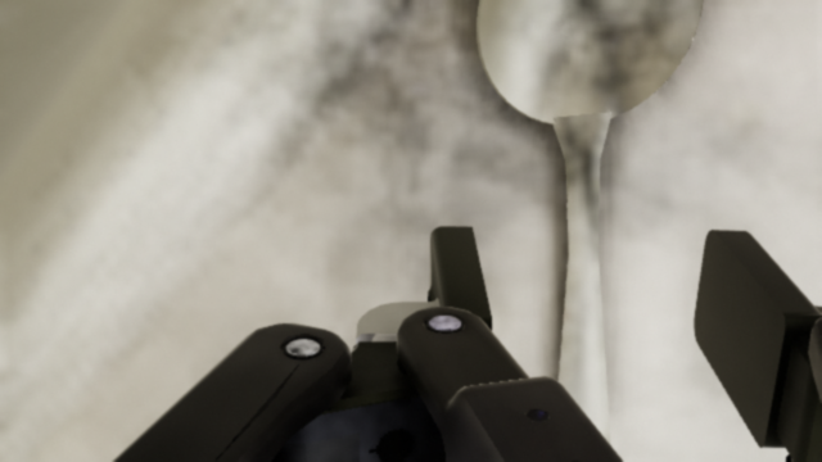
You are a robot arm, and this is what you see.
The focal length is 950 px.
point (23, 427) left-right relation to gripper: left
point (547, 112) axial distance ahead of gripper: 2 cm
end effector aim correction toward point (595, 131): 1 cm to the right; 2 cm up
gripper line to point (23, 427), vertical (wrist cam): 5 cm down
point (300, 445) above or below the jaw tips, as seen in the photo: below
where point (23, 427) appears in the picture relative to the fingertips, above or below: below
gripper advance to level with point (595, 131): 2 cm
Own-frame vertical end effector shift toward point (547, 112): up
